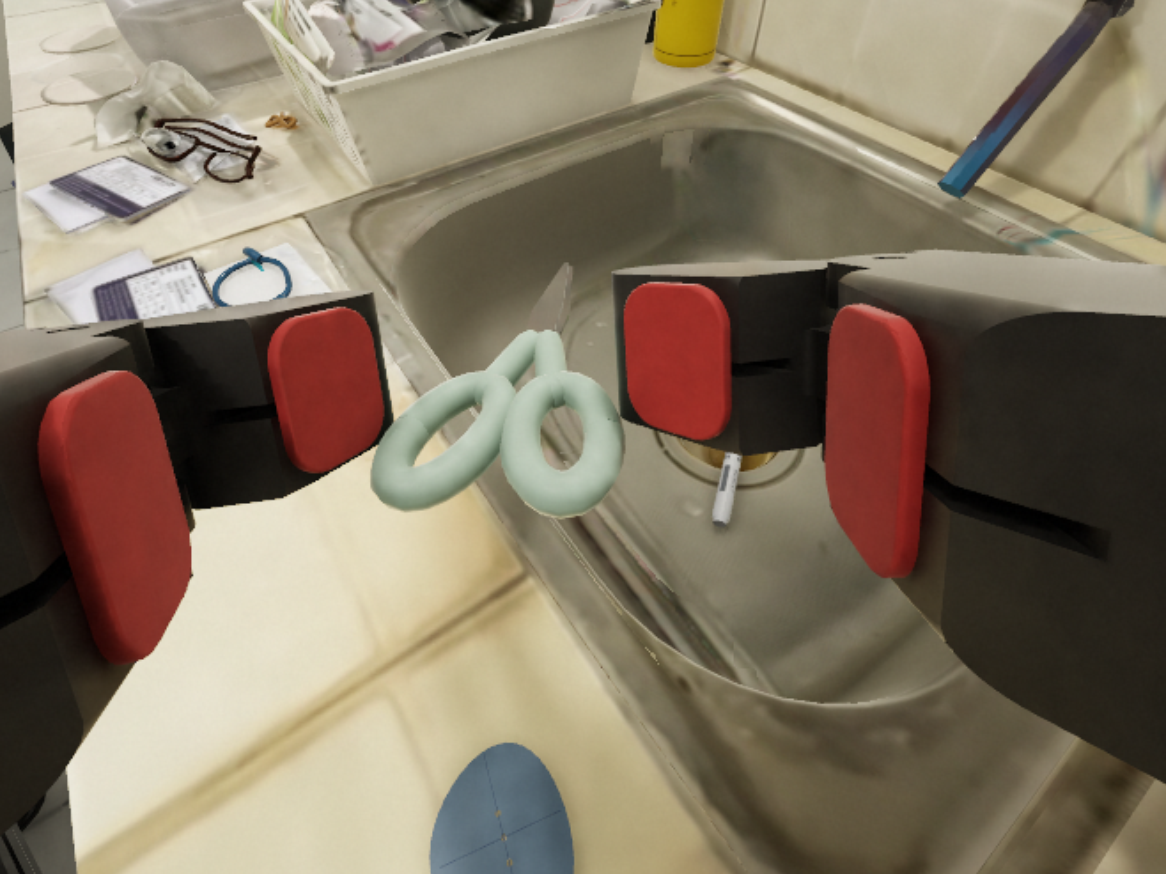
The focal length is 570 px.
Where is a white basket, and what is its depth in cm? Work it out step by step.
Position in the image: (541, 82)
Opposite edges: (290, 90), (632, 91)
Size in the image = sqrt((632 - 290)^2 + (91 - 90)^2) = 342 px
Real size ≈ 27.6 cm
Depth = focal length * real size / size in the image = 570 * 27.6 / 342 = 46.0 cm
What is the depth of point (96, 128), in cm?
46.3
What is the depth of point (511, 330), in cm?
49.3
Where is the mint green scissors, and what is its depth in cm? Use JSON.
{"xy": [413, 488], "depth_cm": 12.9}
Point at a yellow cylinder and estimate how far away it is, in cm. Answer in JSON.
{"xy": [695, 38], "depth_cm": 53.2}
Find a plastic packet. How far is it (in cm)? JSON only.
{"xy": [403, 22], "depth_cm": 38.3}
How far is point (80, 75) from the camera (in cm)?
54.4
